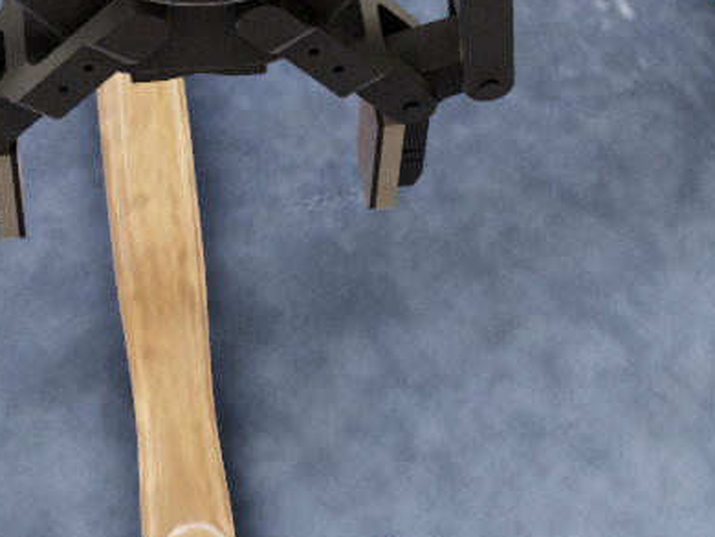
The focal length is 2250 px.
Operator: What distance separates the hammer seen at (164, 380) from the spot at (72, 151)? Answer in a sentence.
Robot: The 3D distance between the hammer seen at (164, 380) and the spot at (72, 151) comes to 9.7 cm.
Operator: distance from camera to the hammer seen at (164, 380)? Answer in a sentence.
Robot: From the lens, the hammer seen at (164, 380) is about 59.5 cm away.
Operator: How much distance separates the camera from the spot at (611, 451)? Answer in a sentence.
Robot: In this image, the depth of the spot at (611, 451) is roughly 61.3 cm.
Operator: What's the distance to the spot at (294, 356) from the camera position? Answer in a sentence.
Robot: The spot at (294, 356) lies at roughly 62.4 cm from the camera.
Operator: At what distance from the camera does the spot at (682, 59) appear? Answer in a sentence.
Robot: Looking through the camera, the spot at (682, 59) is about 69.5 cm away.
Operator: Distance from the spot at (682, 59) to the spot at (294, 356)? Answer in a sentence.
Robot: Taking depth into account, the spot at (294, 356) and the spot at (682, 59) are 16.4 cm apart.
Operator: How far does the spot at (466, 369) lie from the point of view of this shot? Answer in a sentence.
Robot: The spot at (466, 369) sits 62.5 cm from the camera.
